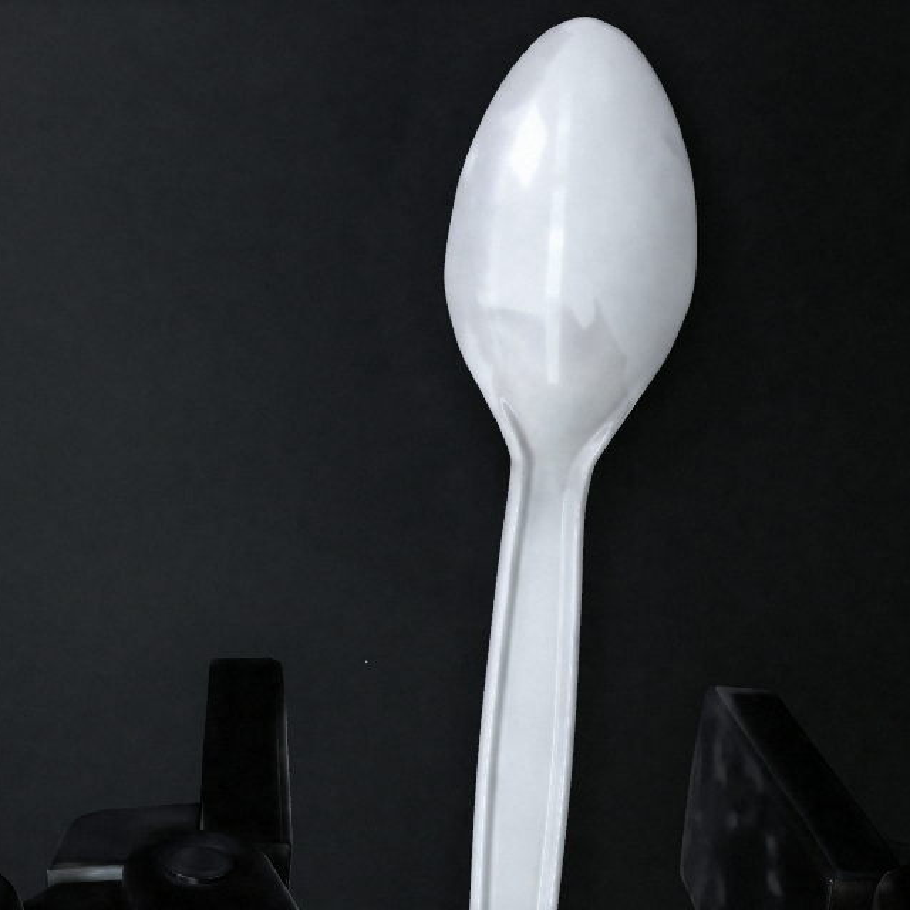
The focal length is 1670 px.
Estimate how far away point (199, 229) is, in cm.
21.2
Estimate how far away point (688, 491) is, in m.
0.220
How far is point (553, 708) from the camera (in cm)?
22.6
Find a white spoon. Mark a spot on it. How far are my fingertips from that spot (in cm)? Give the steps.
Where the fingertips would meet: at (472, 762), depth ≈ 17.0 cm
White spoon: at (580, 111), depth ≈ 19.8 cm
Ahead = object depth - fingertip depth = 19.8 - 17.0 = 2.8 cm
Right of the fingertips ≈ 1.7 cm
Down from the fingertips ≈ -7.2 cm
Straight-line distance = √(ahead² + right² + down²) = √(2.8² + 1.7² + (-7.2)²) = 7.9 cm
